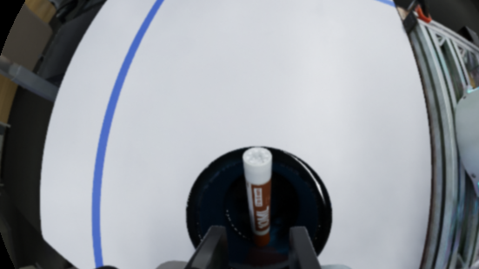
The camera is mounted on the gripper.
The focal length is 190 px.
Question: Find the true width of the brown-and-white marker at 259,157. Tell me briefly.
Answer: Around 1.6 cm, I'd say.

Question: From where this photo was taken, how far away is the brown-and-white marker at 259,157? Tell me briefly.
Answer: Looks like 12.8 cm.

